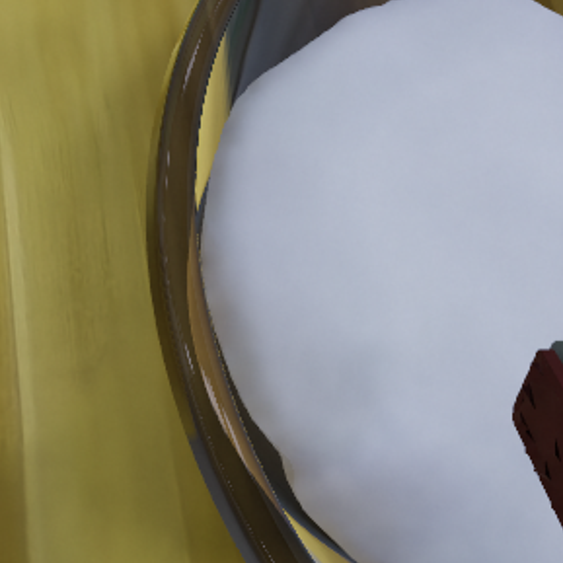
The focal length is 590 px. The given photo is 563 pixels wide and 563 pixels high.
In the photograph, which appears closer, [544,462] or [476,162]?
[544,462]

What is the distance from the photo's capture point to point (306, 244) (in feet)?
0.717

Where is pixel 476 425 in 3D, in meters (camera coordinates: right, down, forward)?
(0.066, 0.048, 0.215)

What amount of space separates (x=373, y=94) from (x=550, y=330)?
12.8 cm

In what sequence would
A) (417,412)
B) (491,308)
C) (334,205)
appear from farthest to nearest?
(491,308) → (334,205) → (417,412)

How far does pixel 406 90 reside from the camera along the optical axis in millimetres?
265

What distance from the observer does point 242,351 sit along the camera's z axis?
8.73 inches

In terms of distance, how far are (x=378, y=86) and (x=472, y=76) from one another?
0.173 ft

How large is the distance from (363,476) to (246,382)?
50 millimetres

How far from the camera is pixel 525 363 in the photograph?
24.9 centimetres

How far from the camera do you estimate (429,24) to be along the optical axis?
0.296 meters

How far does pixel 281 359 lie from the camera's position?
0.685ft

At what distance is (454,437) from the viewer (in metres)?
0.207

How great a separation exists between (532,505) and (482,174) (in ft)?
0.449

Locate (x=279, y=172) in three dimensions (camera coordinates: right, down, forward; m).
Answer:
(-0.001, -0.044, 0.230)

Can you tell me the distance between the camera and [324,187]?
22.4cm

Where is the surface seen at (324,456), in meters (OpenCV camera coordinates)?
(0.013, 0.055, 0.200)

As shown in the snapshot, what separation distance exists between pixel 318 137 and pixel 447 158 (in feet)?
0.223

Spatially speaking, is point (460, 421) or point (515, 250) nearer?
point (460, 421)

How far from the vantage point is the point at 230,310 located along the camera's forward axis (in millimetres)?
227

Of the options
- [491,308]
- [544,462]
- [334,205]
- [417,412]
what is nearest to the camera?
[544,462]
